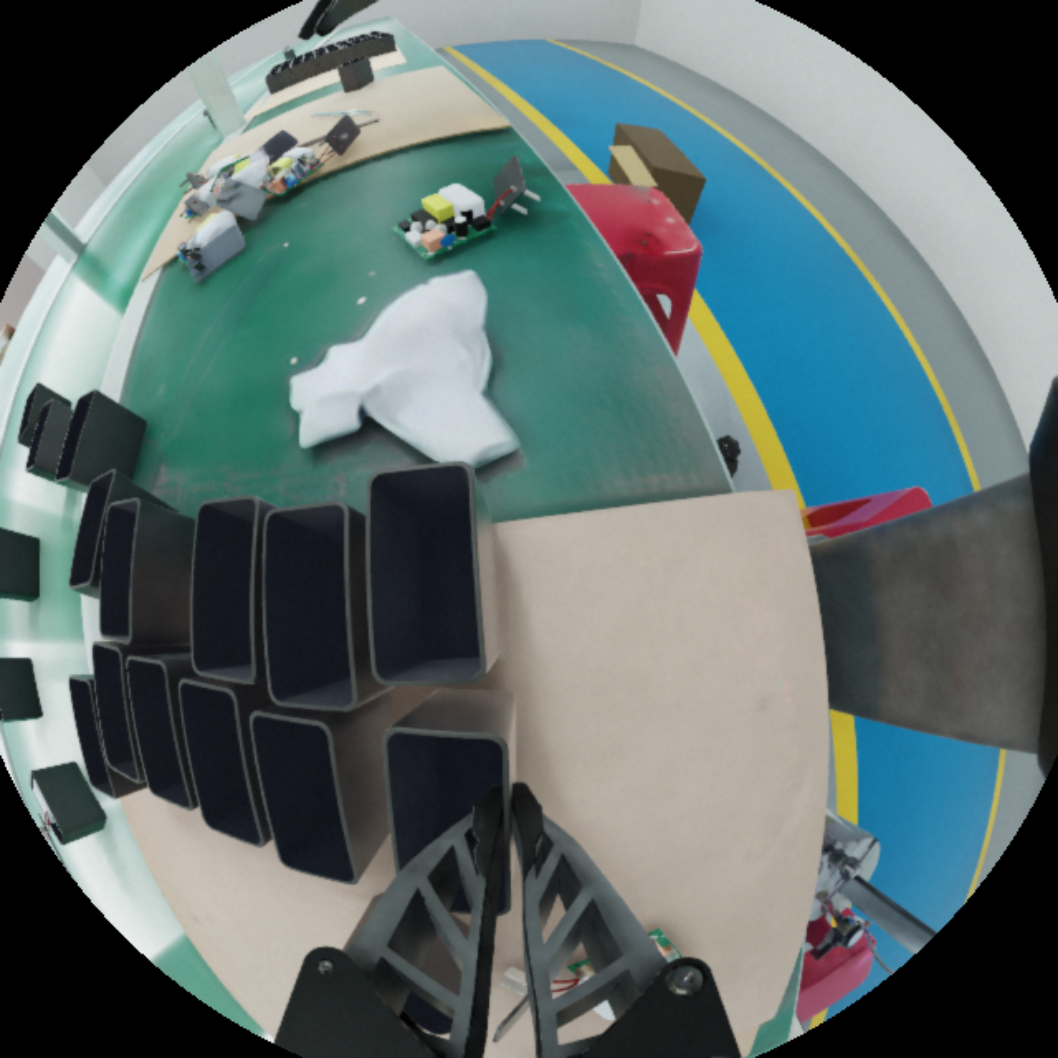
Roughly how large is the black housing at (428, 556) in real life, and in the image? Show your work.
Actual size ≈ 5.6 cm
Edges: (422, 464), (438, 685)
Size in the image = √((438 − 422)² + (685 − 464)²) = 222 px
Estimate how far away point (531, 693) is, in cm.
13.3
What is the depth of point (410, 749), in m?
0.092
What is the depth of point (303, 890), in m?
0.110
